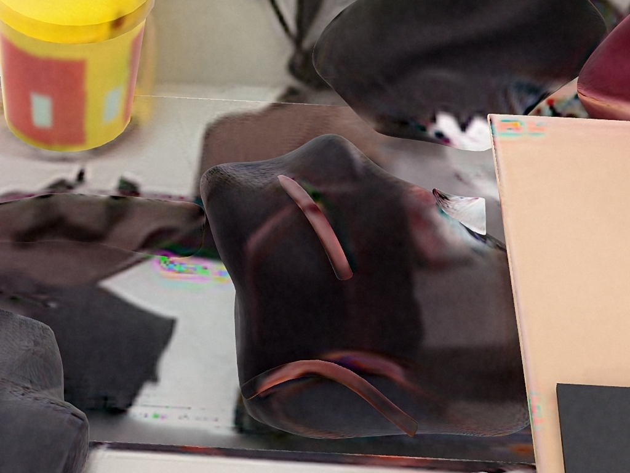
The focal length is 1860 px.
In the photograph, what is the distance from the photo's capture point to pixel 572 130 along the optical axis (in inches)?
47.86

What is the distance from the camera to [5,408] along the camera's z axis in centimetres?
94.4

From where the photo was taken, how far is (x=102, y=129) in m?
1.366

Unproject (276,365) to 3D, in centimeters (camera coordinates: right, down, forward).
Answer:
(-2.2, 7.3, 106.0)

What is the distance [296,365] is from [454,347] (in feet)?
0.318

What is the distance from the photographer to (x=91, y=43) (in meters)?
1.302

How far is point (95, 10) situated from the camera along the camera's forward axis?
1.294m

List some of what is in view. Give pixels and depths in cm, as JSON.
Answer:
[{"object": "yellow tub", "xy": [72, 93], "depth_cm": 133.0}, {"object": "black bag", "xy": [359, 297], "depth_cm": 104.1}]

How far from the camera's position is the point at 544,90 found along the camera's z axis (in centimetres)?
135.0

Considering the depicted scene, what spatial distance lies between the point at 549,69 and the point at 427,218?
11.94 inches

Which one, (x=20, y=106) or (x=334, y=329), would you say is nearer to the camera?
(x=334, y=329)

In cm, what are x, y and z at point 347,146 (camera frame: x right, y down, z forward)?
(1.9, -5.3, 109.7)

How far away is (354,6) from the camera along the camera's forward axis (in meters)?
1.373

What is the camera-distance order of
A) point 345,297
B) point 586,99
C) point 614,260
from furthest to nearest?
1. point 586,99
2. point 614,260
3. point 345,297

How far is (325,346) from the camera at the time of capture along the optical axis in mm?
1050

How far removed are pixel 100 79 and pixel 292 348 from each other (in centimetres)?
35.6

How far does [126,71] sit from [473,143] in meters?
0.256

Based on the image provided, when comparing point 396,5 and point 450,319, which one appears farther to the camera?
point 396,5
